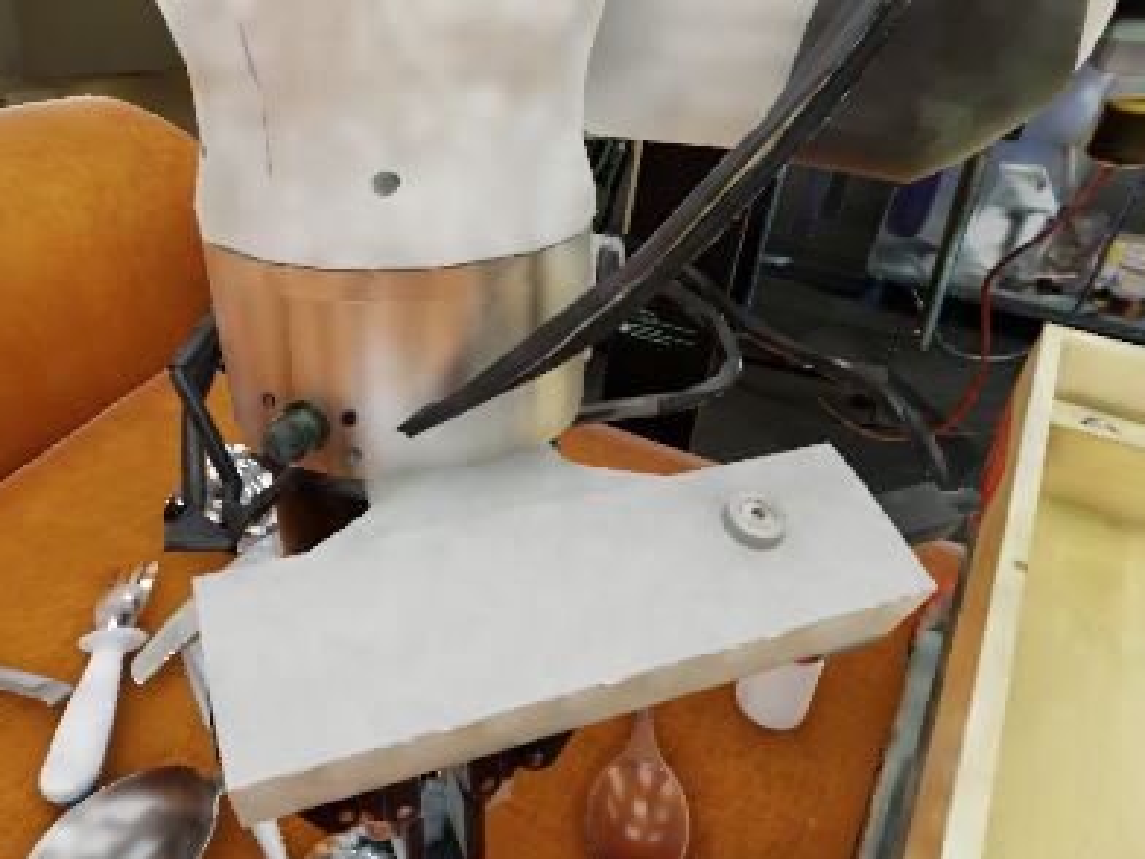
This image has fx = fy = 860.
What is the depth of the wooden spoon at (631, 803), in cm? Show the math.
Real span ≈ 4.5 cm
Opposite edges: (584, 823), (680, 784)
Span in pixels = √((680 − 584)² + (823 − 784)²) = 104 px
Distance = focal length × real span ÷ span in pixels = 860 × 4.5 ÷ 104 = 37.2 cm
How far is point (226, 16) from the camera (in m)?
0.142
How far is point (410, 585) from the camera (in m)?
0.148
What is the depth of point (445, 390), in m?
0.172
